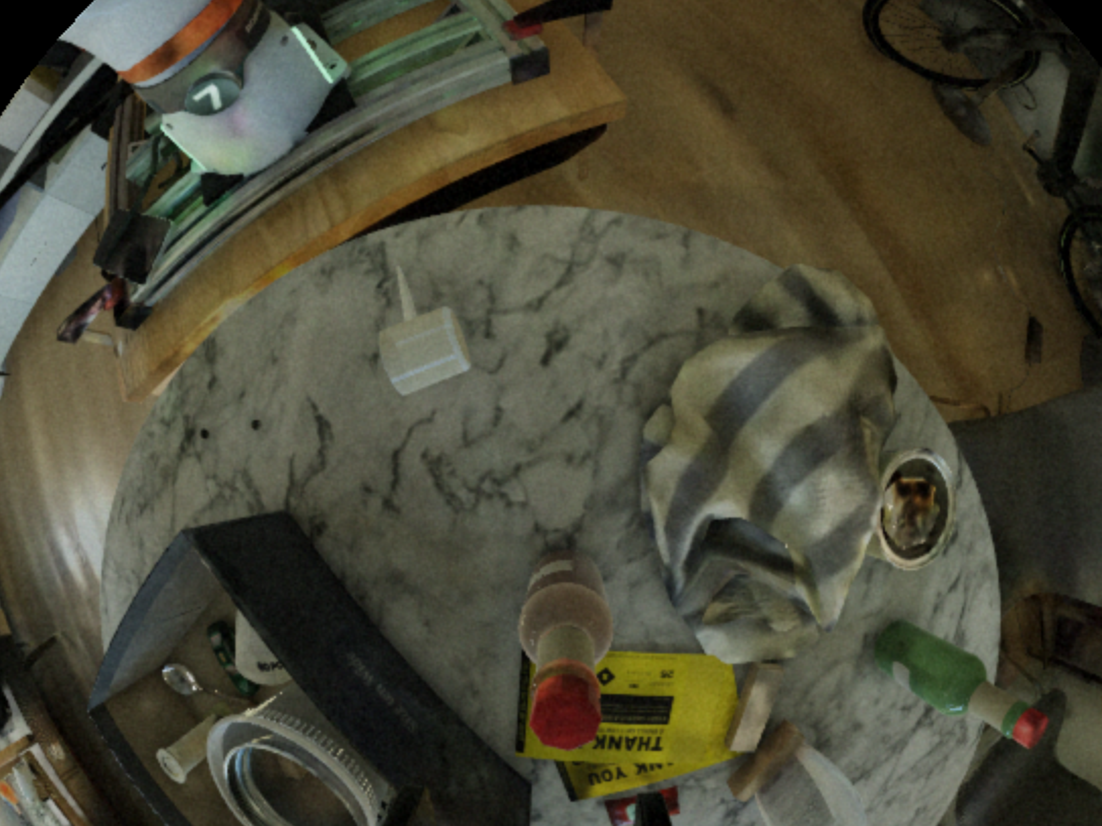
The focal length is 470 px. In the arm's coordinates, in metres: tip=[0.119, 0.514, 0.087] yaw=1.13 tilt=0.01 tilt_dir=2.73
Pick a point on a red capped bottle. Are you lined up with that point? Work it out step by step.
Red capped bottle: at (561, 591)
Spot straight below the gripper: (539, 739)
Offset right in the picture ≈ 0.006 m
Offset up in the picture ≈ 0.030 m
Picture right, in the arm's axes = (cos(yaw), sin(yaw)) = (cos(1.13), sin(1.13)) = (0.427, 0.904)
Picture up, in the arm's axes = (-sin(yaw), cos(yaw)) = (-0.904, 0.427)
Move = offset right · picture right + offset up · picture up = 0.006 · (0.427, 0.904) + 0.030 · (-0.904, 0.427) = (-0.025, 0.018) m
Goal = tip + move = (0.119, 0.514) + (-0.025, 0.018) = (0.094, 0.532) m
Distance to move = √((-0.025)² + 0.018²) = 0.031 m
Lined up (within 0.02 m)? 0.031 ≥ 0.02, so no
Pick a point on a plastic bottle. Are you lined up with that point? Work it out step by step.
Plastic bottle: at (804, 790)
Spot straight below the gripper: (539, 739)
Offset right in the picture ≈ 0.186 m
Offset up in the picture ≈ -0.150 m
Picture right, in the arm's axes = (cos(yaw), sin(yaw)) = (cos(1.13), sin(1.13)) = (0.427, 0.904)
Picture up, in the arm's axes = (-sin(yaw), cos(yaw)) = (-0.904, 0.427)
Move = offset right · picture right + offset up · picture up = 0.186 · (0.427, 0.904) + (-0.150) · (-0.904, 0.427) = (0.215, 0.104) m
Goal = tip + move = (0.119, 0.514) + (0.215, 0.104) = (0.334, 0.618) m
Distance to move = √(0.215² + 0.104²) = 0.239 m
Lined up (within 0.02 m)? 0.239 ≥ 0.02, so no
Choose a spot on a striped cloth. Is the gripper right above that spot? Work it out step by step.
Striped cloth: at (745, 431)
Spot straight below the gripper: (539, 739)
Offset right in the picture ≈ 0.109 m
Offset up in the picture ≈ 0.110 m
Picture right, in the arm's axes = (cos(yaw), sin(yaw)) = (cos(1.13), sin(1.13)) = (0.427, 0.904)
Picture up, in the arm's axes = (-sin(yaw), cos(yaw)) = (-0.904, 0.427)
Move = offset right · picture right + offset up · picture up = 0.109 · (0.427, 0.904) + 0.110 · (-0.904, 0.427) = (-0.053, 0.146) m
Goal = tip + move = (0.119, 0.514) + (-0.053, 0.146) = (0.066, 0.660) m
Distance to move = √((-0.053)² + 0.146²) = 0.155 m
Lined up (within 0.02 m)? 0.155 ≥ 0.02, so no
